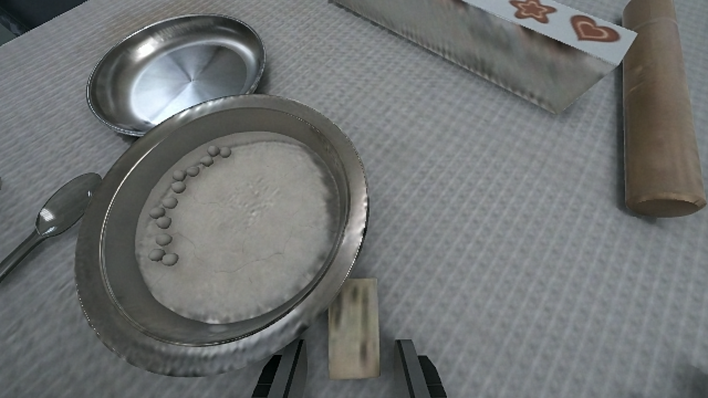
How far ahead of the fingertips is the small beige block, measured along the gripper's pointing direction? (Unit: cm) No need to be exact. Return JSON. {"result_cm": 1}
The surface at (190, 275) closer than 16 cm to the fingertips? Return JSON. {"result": true}
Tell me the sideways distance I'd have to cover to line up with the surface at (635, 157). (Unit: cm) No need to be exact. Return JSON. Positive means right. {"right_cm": 19}
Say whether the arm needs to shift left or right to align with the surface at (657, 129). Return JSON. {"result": "right"}
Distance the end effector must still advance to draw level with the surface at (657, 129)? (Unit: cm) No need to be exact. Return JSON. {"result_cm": 7}
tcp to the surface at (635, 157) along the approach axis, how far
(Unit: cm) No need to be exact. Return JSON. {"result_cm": 7}
